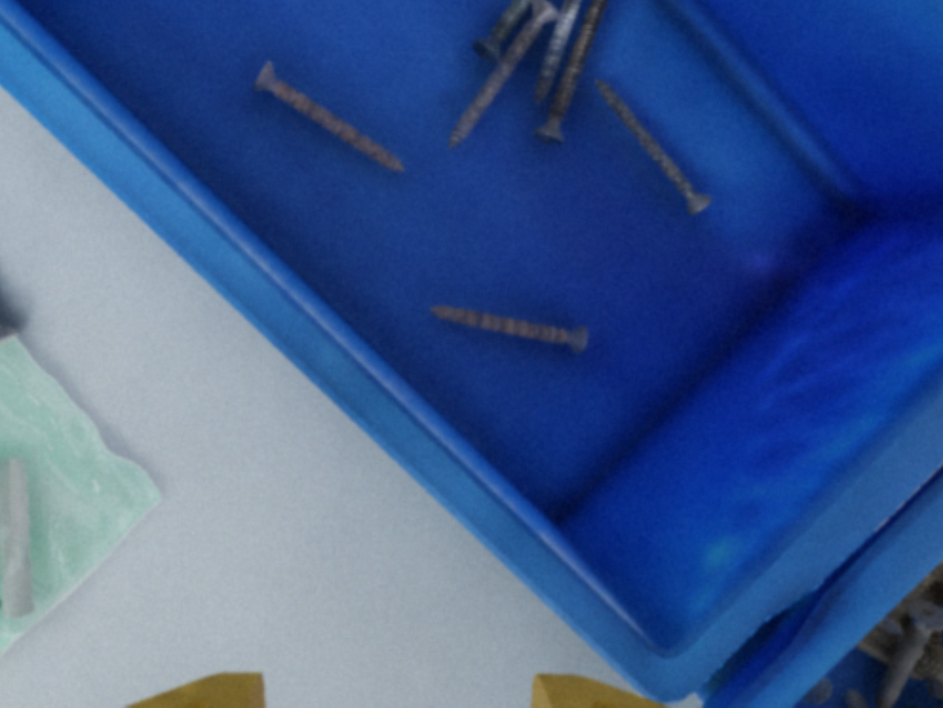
Input: Should you shift left or right to be lined up with the screw at <923, 627>?
Output: Right.
Input: how much further does the gripper need to advance to be level with the screw at <923, 627>
Output: Around 6 cm.
Input: With respect to the gripper, is point <812, 604> located on the left or on the right?
Output: Right.
Input: find the forward offset of point <812, 604> from the fingertips along the tool axis
Output: Around 3 cm.
Input: In image terms, is point <759, 486> left of the end effector? Yes or no?
Output: No.
